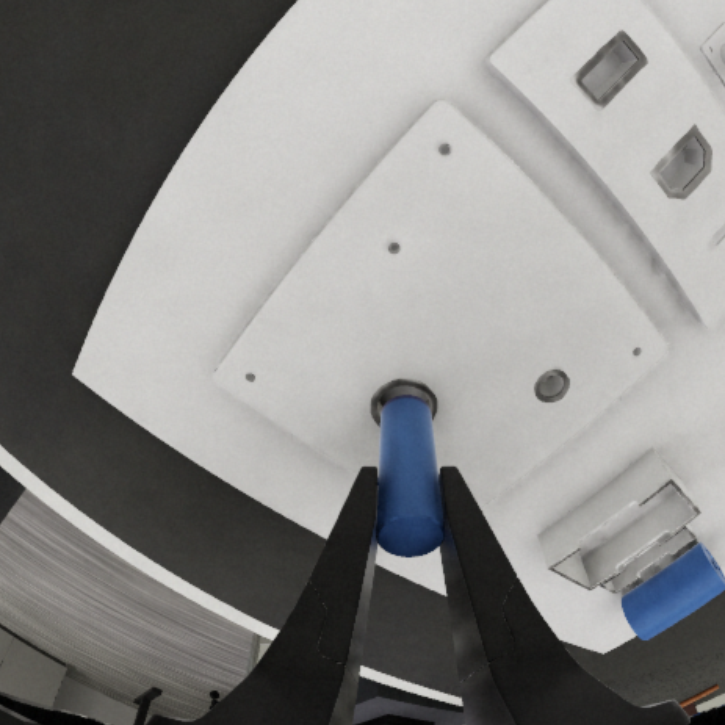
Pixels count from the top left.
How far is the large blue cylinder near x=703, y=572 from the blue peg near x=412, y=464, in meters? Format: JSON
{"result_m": 0.199}
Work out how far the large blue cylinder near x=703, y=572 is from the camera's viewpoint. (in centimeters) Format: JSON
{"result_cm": 17.6}
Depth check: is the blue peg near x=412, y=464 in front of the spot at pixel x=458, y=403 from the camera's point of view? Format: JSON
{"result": true}
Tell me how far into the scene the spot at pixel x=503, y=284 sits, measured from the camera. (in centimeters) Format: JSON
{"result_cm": 12.5}
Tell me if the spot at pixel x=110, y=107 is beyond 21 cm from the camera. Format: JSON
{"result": false}
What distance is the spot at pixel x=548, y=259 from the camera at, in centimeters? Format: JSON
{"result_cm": 12.0}
